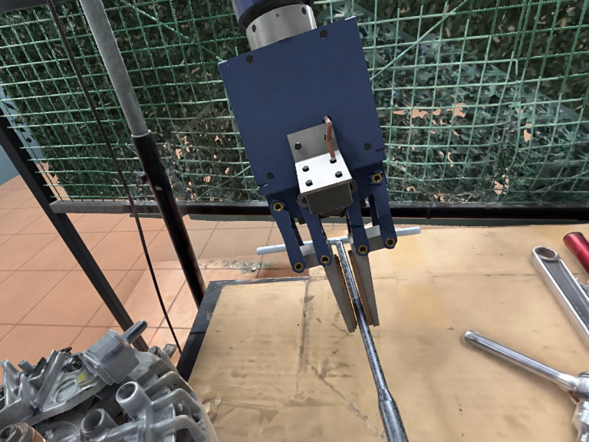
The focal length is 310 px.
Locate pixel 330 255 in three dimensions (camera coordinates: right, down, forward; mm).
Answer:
(24, 23, 209)

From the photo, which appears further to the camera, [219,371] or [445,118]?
[445,118]

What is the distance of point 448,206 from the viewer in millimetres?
517

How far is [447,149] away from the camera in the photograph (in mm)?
457

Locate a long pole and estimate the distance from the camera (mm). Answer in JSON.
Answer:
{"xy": [107, 45], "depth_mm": 397}

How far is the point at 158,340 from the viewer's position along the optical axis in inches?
46.02

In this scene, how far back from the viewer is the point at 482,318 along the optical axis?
0.312m

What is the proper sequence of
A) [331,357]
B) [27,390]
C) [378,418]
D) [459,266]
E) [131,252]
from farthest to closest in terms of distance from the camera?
[131,252] > [459,266] > [331,357] > [378,418] > [27,390]

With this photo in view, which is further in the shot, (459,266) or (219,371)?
(459,266)

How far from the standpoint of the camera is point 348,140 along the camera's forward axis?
0.613ft

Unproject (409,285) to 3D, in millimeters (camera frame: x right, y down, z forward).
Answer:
(132, 74, 358)

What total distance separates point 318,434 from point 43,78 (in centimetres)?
73.8

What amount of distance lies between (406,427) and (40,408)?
23.5 cm

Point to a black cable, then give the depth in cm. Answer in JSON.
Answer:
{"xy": [154, 280], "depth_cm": 64.0}

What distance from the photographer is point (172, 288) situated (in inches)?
54.90

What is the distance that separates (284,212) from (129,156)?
572 millimetres

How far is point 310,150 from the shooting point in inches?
7.36

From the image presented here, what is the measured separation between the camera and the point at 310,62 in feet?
0.581

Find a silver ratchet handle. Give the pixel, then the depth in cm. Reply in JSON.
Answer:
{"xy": [574, 385], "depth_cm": 23.6}

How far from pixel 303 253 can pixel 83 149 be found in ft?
2.086
